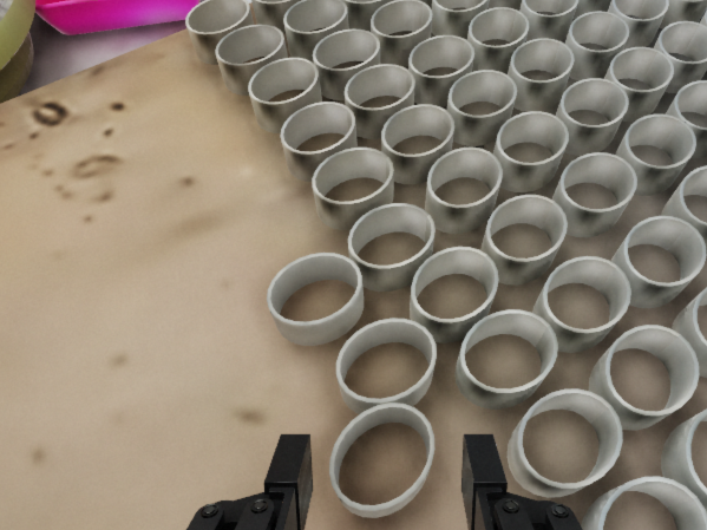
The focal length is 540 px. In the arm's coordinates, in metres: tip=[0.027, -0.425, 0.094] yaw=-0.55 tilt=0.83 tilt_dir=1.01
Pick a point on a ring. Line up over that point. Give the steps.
Ring: at (325, 117)
Where the gripper would land: (387, 487)
Offset right in the picture ≈ -0.029 m
Offset up in the picture ≈ 0.155 m
Picture right, in the arm's axes = (cos(yaw), sin(yaw)) = (cos(-0.55), sin(-0.55)) = (0.853, -0.523)
Picture up, in the arm's axes = (-sin(yaw), cos(yaw)) = (0.523, 0.853)
Move = offset right × picture right + offset up × picture up = -0.029 × (0.853, -0.523) + 0.155 × (0.523, 0.853) = (0.056, 0.147) m
New position = tip + move = (0.027, -0.425) + (0.056, 0.147) = (0.083, -0.278) m
Distance to move = √(0.056² + 0.147²) = 0.157 m
Lined up before moving (within 0.02 m)? 0.157 ≥ 0.02, so no
